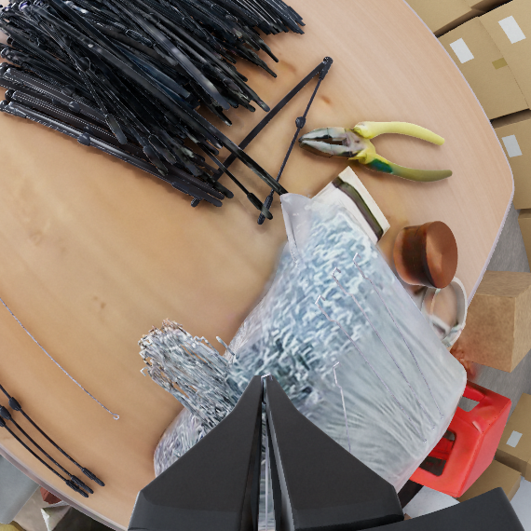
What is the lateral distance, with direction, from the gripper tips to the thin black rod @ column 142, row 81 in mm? 69 mm left
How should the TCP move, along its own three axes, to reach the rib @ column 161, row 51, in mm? 61 mm left; 165 mm up; 87 mm forward
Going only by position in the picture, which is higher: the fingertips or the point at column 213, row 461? The fingertips
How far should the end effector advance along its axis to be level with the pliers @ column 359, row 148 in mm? Around 149 mm
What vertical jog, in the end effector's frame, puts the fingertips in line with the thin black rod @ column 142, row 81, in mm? 143 mm up
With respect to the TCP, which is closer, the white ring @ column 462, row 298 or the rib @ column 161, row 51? The rib
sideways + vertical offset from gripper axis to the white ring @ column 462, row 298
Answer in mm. 229 mm right; 37 mm down
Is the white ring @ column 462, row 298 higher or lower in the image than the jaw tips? Higher
